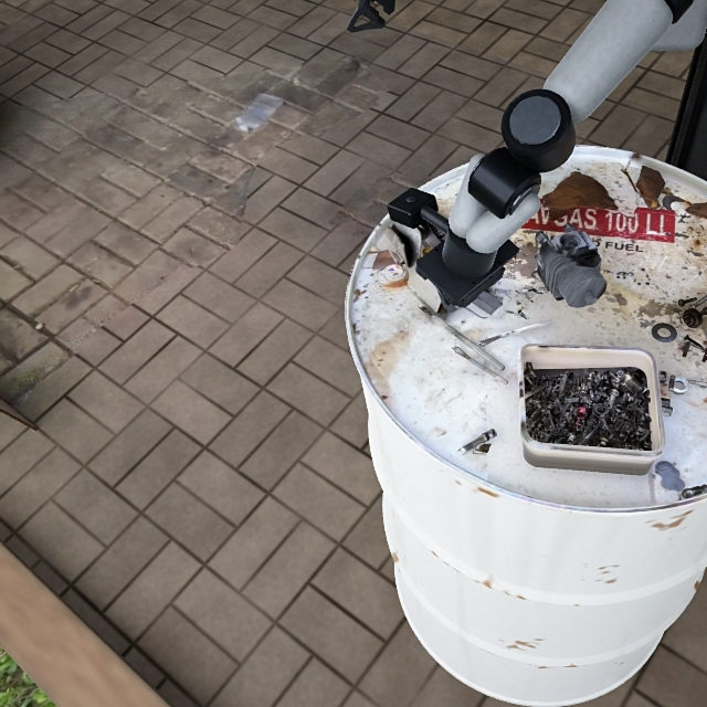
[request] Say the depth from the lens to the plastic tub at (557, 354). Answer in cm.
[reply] 89.6 cm
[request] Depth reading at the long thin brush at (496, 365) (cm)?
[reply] 94.3 cm
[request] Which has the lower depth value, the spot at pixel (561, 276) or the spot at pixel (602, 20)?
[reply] the spot at pixel (602, 20)
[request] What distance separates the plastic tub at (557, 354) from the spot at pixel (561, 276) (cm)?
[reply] 10.3 cm
